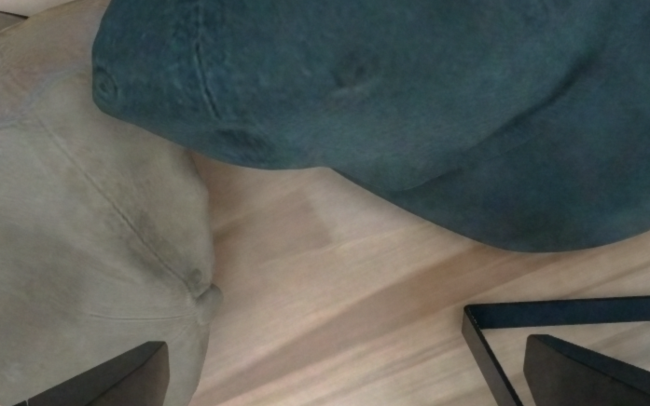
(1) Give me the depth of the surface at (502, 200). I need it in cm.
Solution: 18.4
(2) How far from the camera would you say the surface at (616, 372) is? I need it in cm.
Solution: 8.2
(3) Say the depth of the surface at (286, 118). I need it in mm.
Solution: 115
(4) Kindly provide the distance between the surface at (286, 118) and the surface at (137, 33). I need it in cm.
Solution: 4.0
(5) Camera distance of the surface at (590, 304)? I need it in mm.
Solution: 239
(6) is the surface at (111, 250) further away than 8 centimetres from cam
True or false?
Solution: True.
